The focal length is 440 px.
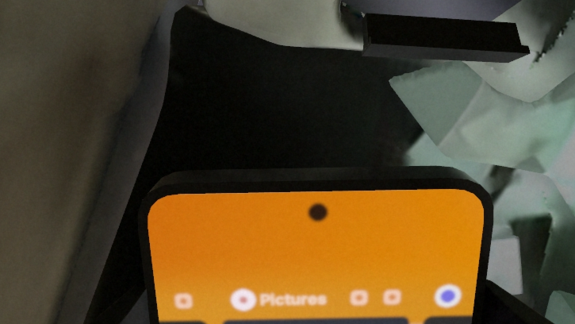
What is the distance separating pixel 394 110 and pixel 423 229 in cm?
6.3

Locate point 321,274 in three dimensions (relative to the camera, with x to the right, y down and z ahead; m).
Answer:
(0.008, 0.026, 0.102)

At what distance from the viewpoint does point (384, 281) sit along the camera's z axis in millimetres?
103

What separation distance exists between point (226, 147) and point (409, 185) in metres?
0.075

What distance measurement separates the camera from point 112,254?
0.503 feet

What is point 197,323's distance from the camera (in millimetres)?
106

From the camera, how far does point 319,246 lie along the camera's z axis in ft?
0.328

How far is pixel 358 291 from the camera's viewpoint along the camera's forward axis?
0.103m

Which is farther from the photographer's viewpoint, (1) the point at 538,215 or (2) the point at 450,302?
(1) the point at 538,215

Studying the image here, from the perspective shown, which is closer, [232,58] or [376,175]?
[376,175]

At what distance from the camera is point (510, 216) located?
15.4 cm

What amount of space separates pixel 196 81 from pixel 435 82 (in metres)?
0.081

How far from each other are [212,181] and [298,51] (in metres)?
0.073

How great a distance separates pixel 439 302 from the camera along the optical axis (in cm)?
10.4

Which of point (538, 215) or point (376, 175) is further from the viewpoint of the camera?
point (538, 215)

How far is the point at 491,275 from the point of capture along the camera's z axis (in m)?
0.149

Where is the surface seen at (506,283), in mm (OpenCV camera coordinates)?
(74, 41, 149)
